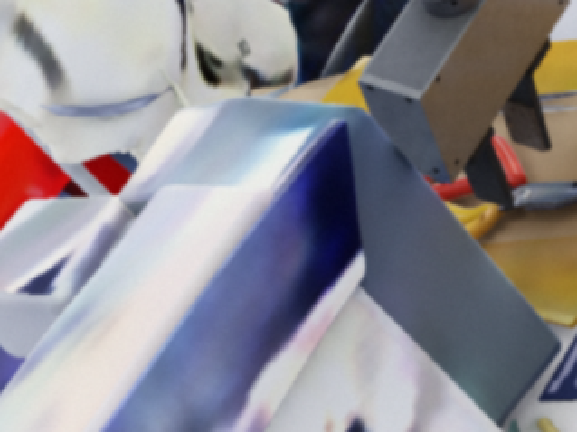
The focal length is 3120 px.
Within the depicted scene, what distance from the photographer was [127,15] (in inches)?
78.84

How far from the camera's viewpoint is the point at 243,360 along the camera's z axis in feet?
5.487

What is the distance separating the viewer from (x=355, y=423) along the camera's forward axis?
171.8 cm

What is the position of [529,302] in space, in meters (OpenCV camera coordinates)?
(0.139, 0.050, 1.799)

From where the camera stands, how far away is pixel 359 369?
1.724 m

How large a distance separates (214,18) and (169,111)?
0.080m

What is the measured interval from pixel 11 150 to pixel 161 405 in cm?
181.4

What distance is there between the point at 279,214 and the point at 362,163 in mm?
62

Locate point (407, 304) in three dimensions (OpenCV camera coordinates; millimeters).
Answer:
(67, 50, 1754)

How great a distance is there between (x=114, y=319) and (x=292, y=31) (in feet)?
1.645

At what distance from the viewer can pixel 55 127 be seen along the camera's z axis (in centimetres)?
200.0

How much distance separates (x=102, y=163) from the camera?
3.491 metres

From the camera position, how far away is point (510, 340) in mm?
1796

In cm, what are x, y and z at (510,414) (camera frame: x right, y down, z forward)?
(13.0, 11.6, 182.7)

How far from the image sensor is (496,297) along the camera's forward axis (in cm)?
178.4

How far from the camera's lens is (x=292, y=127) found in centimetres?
174.3
